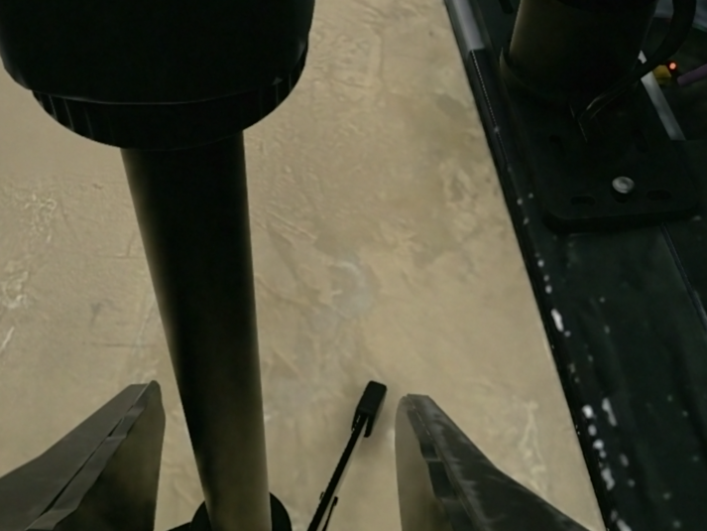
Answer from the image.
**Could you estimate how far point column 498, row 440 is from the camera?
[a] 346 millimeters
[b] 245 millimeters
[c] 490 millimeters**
a

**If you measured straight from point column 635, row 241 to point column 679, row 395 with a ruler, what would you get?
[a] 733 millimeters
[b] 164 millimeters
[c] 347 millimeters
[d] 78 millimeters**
d

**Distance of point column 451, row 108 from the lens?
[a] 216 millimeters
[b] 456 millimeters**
b

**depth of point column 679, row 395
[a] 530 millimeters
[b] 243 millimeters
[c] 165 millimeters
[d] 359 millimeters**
d

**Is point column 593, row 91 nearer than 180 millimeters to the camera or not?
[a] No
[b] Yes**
a

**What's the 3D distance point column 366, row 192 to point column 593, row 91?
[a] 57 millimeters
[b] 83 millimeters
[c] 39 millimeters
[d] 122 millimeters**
d

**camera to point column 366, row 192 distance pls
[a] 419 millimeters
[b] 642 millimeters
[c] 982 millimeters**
a

